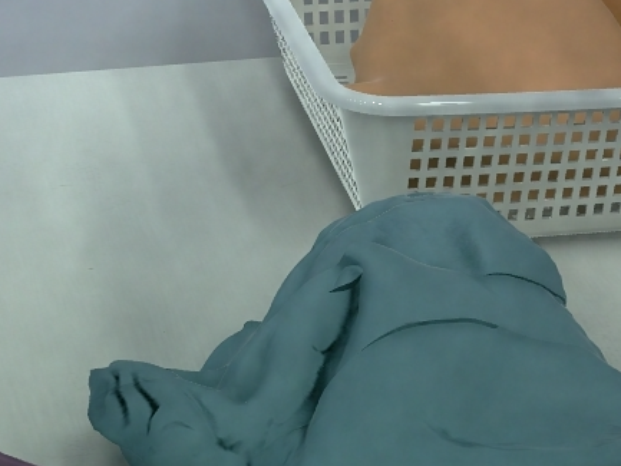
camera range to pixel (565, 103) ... 1.58 meters
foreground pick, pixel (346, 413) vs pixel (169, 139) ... Pixel (346, 413)
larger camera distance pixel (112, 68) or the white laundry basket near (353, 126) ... Pixel (112, 68)
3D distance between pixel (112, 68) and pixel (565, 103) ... 0.44 meters
